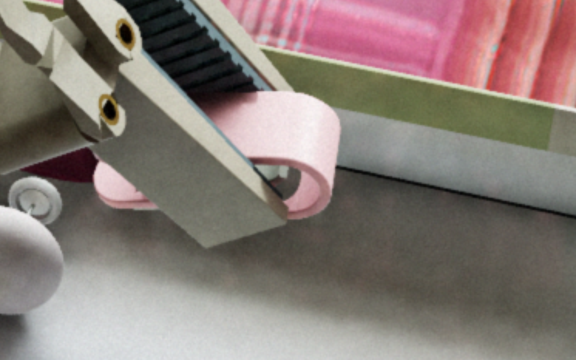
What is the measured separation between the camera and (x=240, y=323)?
507 mm

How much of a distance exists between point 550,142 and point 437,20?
0.066m

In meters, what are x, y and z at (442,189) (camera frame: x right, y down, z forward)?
(0.035, 0.002, 0.529)

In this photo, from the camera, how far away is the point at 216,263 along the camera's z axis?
0.516 metres

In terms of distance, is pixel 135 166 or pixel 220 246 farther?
pixel 220 246

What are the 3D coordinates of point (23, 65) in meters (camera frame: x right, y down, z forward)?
(-0.049, -0.021, 0.435)

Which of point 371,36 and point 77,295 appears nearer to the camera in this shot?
point 77,295

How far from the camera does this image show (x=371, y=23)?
56.1 cm

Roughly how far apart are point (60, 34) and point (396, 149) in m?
0.128

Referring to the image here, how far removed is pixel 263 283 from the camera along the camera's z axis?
1.684 feet

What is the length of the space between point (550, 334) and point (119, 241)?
9.7cm

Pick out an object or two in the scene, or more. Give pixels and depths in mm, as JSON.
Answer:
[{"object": "white round knob", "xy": [2, 238], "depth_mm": 490}]

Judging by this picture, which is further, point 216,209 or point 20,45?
point 216,209

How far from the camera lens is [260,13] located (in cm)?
56.1

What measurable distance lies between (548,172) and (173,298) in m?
0.087

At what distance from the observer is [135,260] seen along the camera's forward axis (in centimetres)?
51.7

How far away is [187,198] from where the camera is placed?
0.469 m

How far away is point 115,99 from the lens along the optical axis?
16.64 inches
